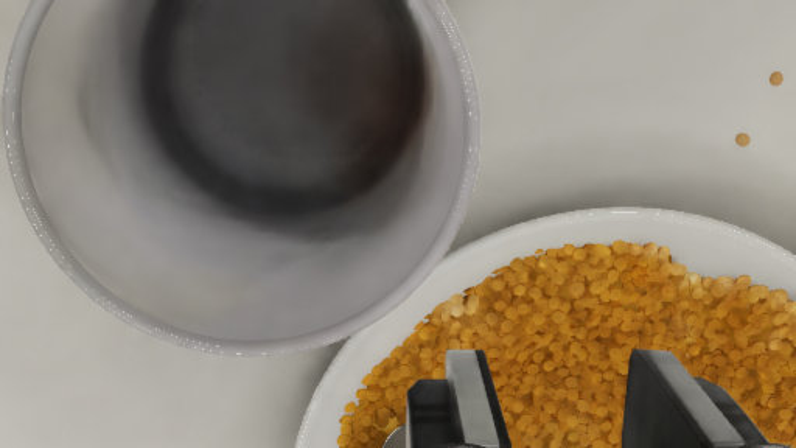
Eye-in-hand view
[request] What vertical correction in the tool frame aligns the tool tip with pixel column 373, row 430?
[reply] down: 6.2 centimetres
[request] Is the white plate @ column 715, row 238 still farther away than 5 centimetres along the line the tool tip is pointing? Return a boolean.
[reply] true
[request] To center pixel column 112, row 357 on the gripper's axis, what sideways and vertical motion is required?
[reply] left: 11.2 centimetres and down: 4.3 centimetres
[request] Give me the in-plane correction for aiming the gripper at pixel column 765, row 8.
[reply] right: 8.2 centimetres and up: 6.2 centimetres
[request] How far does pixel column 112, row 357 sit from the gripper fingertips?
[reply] 17.1 centimetres
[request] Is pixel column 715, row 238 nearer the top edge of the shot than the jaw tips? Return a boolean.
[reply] true
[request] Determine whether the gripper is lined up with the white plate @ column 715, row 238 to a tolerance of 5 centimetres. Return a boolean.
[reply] false
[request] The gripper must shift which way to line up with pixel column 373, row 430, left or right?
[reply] left
